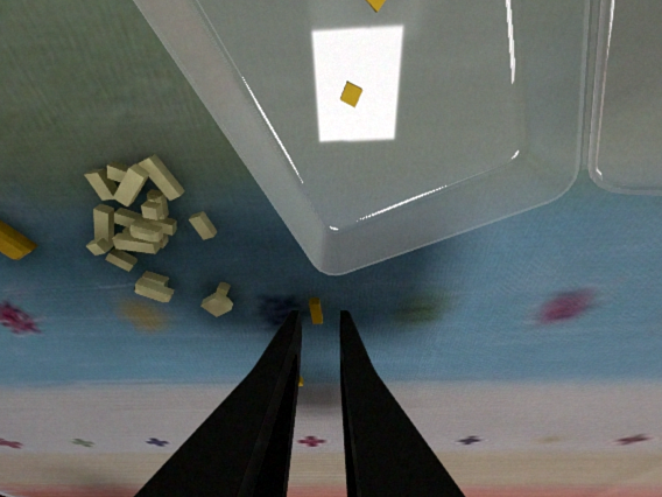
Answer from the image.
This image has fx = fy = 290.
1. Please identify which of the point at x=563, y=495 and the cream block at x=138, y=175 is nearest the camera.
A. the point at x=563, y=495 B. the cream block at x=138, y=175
B
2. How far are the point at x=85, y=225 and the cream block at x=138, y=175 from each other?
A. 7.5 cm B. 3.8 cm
B
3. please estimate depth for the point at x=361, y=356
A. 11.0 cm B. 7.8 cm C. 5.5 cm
B
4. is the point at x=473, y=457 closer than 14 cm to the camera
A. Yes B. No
B
